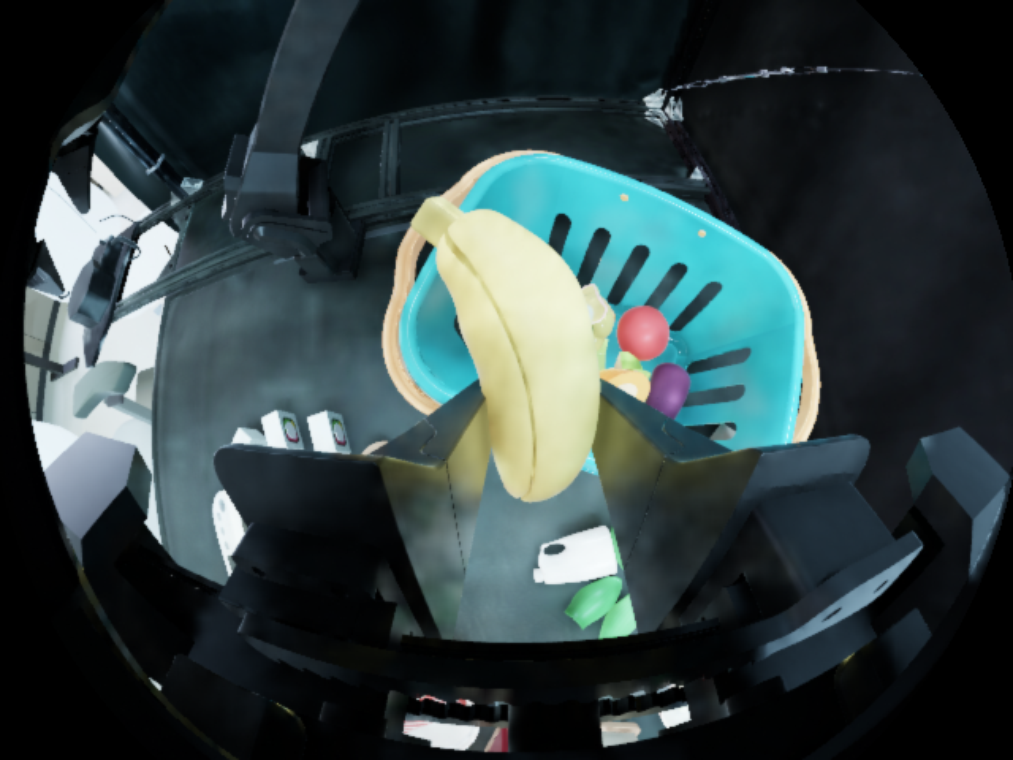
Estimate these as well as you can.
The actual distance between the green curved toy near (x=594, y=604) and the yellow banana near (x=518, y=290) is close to 11.3in.
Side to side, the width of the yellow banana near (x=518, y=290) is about 1.1in.
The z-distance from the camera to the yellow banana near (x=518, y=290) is 2.8in.
